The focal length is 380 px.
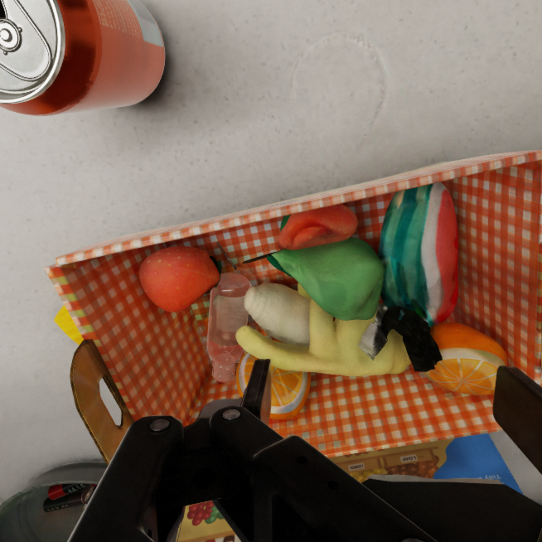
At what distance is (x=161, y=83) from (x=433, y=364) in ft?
0.85

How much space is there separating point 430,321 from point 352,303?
6.1cm

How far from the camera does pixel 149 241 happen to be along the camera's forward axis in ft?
0.64

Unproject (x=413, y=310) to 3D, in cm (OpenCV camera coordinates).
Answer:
(10.0, 2.7, 26.5)

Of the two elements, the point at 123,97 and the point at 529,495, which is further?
the point at 529,495

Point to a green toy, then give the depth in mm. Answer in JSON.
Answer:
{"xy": [342, 278], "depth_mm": 237}

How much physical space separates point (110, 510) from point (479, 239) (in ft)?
0.79

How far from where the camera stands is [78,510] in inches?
17.57

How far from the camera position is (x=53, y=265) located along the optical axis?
0.675 ft

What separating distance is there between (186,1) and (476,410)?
32.5 centimetres

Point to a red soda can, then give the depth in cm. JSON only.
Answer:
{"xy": [6, 8], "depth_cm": 14.1}

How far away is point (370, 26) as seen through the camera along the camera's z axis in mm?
236

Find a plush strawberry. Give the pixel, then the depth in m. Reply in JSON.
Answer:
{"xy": [197, 273], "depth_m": 0.255}

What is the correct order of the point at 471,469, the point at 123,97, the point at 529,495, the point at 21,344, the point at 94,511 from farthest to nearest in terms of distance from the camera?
the point at 529,495 > the point at 21,344 > the point at 471,469 > the point at 123,97 > the point at 94,511

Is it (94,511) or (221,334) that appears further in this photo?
(221,334)

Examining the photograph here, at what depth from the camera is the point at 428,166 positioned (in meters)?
0.27

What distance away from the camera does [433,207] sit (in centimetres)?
22.5

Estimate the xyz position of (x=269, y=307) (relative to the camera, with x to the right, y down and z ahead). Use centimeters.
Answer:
(0.0, 2.5, 27.5)

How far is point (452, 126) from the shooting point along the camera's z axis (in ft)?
0.85

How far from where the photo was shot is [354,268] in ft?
0.78

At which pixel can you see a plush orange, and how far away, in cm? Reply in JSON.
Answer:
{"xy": [464, 351], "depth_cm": 23.8}

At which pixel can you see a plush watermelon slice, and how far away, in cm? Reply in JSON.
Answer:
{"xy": [421, 252], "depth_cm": 23.1}
